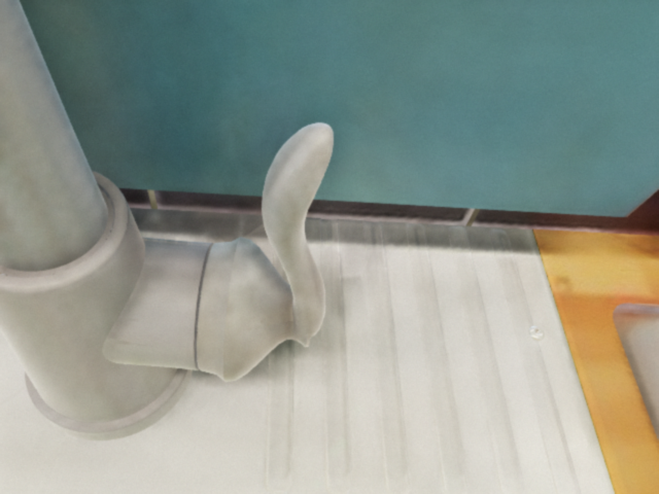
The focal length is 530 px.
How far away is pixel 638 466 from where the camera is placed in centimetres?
17.4

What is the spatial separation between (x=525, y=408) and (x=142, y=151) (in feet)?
0.49

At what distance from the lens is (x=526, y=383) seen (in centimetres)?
18.7

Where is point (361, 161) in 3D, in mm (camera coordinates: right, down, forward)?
(9, -24, 146)

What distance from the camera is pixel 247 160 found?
0.14 metres

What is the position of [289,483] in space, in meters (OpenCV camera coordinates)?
(-0.012, 0.071, 0.159)

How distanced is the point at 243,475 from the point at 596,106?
0.462 ft

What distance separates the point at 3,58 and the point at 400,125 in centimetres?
8.8

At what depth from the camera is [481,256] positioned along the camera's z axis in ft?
0.71

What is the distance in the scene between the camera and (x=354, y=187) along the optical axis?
0.514 ft

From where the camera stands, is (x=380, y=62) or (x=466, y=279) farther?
(x=466, y=279)

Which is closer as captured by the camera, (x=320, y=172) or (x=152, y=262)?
(x=320, y=172)

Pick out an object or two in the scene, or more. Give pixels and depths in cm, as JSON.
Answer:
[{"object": "faucet handle", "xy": [237, 337], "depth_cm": 12.3}]

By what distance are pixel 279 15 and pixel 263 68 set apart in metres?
0.01

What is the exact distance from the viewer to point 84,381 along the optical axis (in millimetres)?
133

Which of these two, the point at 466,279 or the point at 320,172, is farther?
the point at 466,279

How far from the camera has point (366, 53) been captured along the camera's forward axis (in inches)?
4.56

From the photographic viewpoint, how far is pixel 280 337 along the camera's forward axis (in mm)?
135
